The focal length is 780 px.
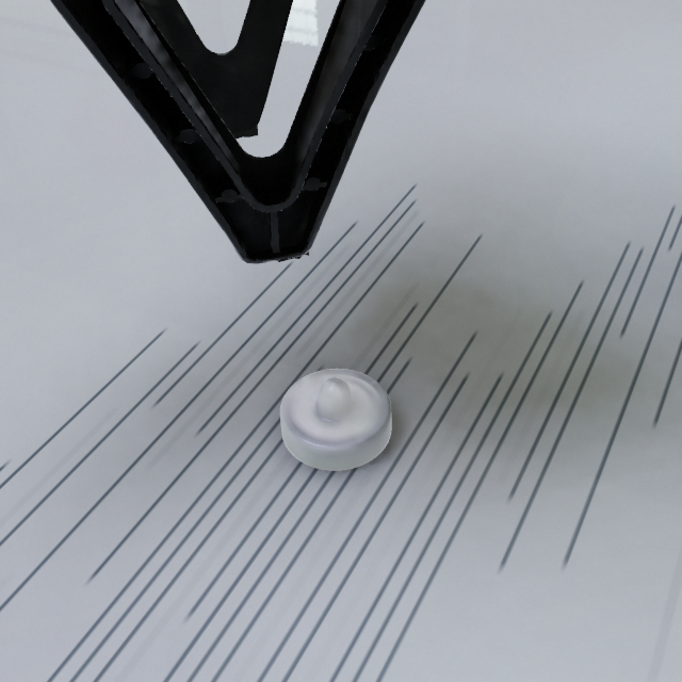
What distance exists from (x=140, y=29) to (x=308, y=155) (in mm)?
35

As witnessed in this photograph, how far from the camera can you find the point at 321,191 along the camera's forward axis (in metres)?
0.145

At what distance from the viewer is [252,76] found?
187 mm

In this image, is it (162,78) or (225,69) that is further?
(225,69)

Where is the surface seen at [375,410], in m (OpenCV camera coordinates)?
(0.009, 0.018, 0.205)

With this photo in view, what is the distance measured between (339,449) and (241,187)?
0.270 ft

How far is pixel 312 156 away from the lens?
0.443ft

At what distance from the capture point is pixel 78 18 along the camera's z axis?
0.105 m

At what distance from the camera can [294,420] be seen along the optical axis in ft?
0.669

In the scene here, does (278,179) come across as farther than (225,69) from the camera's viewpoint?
No

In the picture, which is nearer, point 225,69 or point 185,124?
point 185,124

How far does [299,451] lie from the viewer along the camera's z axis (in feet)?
0.661

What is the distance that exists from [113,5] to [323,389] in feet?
0.379

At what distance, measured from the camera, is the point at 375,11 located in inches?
4.48

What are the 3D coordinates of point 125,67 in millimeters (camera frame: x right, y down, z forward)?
(-32, -41, 118)

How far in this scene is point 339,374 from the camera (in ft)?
0.709

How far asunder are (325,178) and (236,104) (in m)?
0.059
